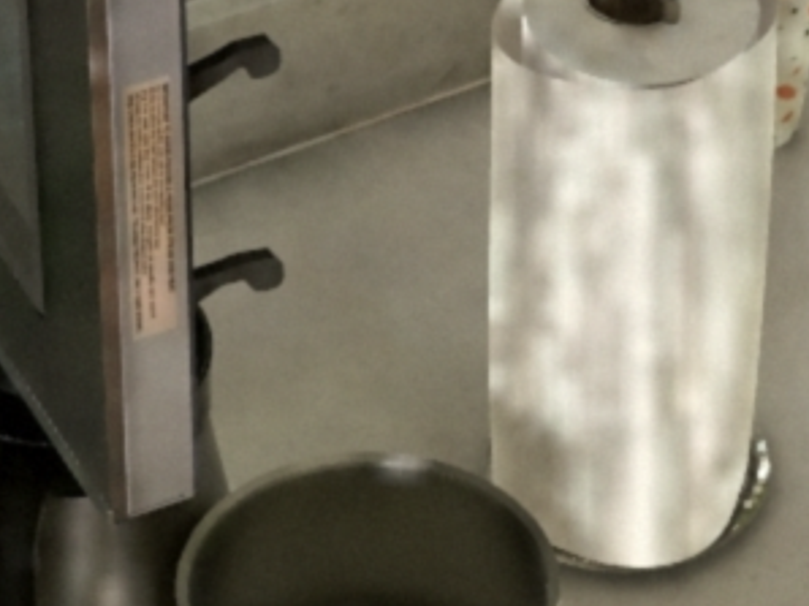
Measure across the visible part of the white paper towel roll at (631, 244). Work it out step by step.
Real span ~ 13.0 cm
Edges: (489, 240), (767, 249)
Apparent span = sqrt((767 - 489)**2 + (249 - 240)**2) = 278 px
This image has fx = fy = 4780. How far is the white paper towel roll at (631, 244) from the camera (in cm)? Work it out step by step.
Depth = focal length * real span / apparent span = 4780 * 13.0 / 278 = 223.5 cm
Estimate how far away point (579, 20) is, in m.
2.148
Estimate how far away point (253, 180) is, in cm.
251.2
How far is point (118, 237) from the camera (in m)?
1.479
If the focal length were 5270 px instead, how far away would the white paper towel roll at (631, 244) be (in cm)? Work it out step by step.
Depth = focal length * real span / apparent span = 5270 * 13.0 / 278 = 246.4 cm
